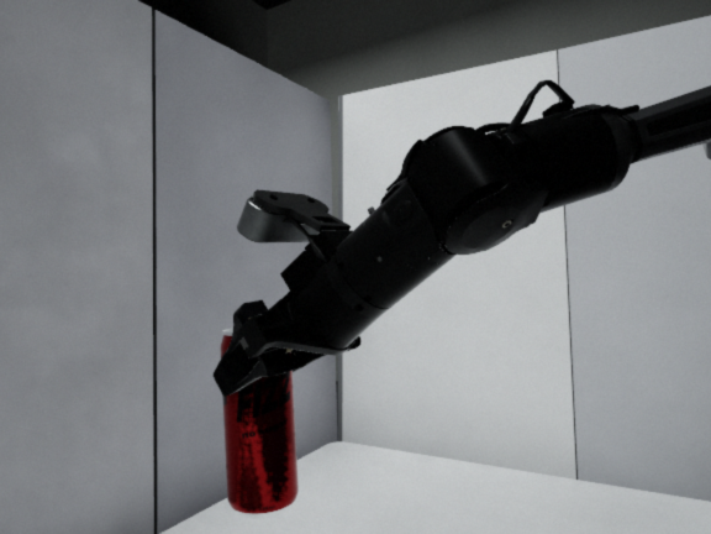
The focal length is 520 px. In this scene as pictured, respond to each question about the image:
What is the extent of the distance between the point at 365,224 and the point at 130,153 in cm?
41.0

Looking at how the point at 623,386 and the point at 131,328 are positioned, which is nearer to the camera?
the point at 131,328

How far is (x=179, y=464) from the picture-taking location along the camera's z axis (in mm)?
670

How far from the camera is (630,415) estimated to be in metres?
0.76

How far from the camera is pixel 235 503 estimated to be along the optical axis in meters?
0.40

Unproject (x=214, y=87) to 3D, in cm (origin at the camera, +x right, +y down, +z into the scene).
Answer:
(-20.6, -26.2, 74.7)

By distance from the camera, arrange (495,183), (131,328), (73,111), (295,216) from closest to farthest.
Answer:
(495,183) < (295,216) < (73,111) < (131,328)

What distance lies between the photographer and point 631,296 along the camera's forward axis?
2.522 feet

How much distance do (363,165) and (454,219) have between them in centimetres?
69.0

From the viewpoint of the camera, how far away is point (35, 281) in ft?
1.68

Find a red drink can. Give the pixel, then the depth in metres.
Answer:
[272,465], 0.396 metres

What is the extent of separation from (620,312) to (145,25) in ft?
2.50

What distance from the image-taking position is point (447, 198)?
0.30m

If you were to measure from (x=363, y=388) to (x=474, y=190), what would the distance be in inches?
28.70

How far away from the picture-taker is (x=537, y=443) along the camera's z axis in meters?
0.82

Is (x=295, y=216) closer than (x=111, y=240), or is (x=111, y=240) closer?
(x=295, y=216)

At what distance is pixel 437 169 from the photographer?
0.997 feet

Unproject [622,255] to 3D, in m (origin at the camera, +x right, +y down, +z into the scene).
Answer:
(0.392, -0.017, 0.776)
